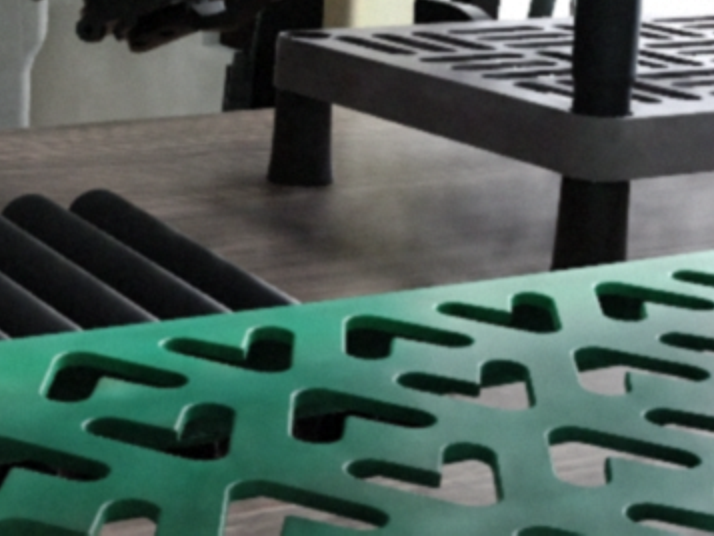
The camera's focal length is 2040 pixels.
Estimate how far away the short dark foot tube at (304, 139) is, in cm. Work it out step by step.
Real size ≈ 2.4 cm
Endpoints: (272, 136), (331, 142)
Size in the image = √((331 − 272)² + (142 − 136)²) = 59 px
Depth = focal length × real size ÷ size in the image = 2040 × 2.4 ÷ 59 = 83.0 cm
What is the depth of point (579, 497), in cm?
32.7
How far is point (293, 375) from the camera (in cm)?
37.5
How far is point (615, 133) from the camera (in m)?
0.667
